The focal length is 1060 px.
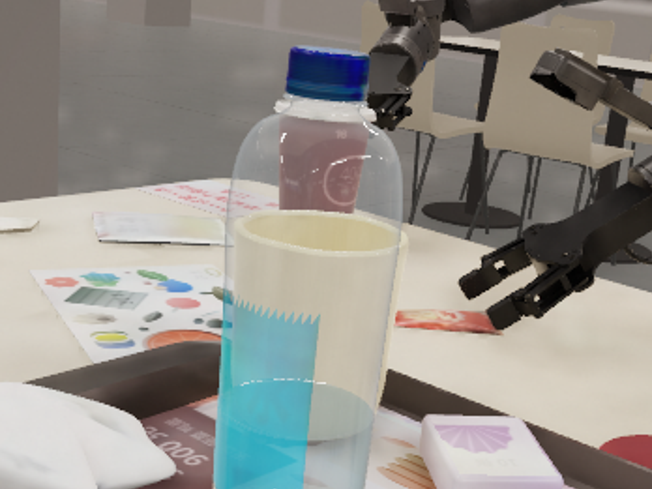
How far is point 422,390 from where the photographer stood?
0.600m

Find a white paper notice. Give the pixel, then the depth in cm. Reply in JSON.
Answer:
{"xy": [218, 199], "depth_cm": 110.4}

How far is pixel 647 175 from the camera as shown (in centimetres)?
76.2

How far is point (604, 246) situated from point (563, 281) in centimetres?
5.0

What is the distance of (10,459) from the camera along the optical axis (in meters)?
0.441

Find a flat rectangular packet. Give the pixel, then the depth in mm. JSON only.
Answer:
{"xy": [188, 235], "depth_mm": 927}

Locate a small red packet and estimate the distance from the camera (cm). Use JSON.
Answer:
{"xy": [448, 315], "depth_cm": 77.8}

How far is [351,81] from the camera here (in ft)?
1.295

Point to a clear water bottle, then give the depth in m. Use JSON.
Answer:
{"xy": [272, 461], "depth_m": 0.412}

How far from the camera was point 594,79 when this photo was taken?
733 mm

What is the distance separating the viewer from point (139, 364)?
58.6 cm

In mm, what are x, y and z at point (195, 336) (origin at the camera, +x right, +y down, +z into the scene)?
(-85, 60, 695)

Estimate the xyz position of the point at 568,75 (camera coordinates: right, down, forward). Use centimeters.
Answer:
(16.7, -11.5, 72.9)

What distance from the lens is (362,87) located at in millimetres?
399

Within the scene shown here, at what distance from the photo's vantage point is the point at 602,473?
52.8cm

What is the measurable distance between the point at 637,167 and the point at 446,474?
0.373m
